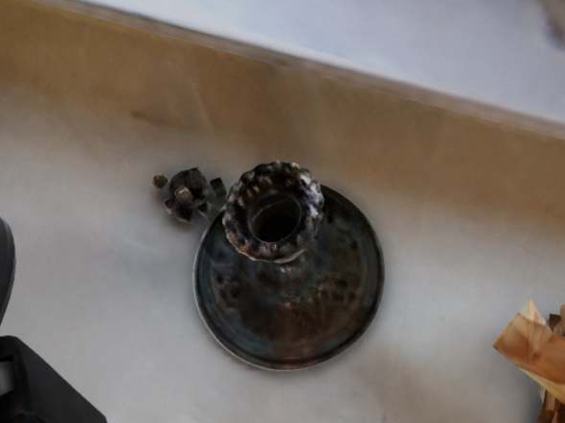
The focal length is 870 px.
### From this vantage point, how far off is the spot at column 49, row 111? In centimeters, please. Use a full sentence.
Relative to the camera, the spot at column 49, row 111 sits at a depth of 46.9cm.

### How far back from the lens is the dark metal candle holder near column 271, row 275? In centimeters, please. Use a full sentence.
The dark metal candle holder near column 271, row 275 lies at roughly 39.9cm from the camera.

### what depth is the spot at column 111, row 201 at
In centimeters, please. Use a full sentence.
The camera sees the spot at column 111, row 201 at a depth of 45.0cm.

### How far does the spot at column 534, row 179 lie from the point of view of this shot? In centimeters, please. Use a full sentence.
From the viewpoint of this photo, the spot at column 534, row 179 is 44.1cm away.

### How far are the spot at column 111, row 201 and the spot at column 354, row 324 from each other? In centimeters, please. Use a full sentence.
The spot at column 111, row 201 and the spot at column 354, row 324 sit about 14.1cm from each other.

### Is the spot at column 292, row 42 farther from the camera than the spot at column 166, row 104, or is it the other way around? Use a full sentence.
Looking at the spot at column 292, row 42 and the spot at column 166, row 104, the one further back is the spot at column 166, row 104.

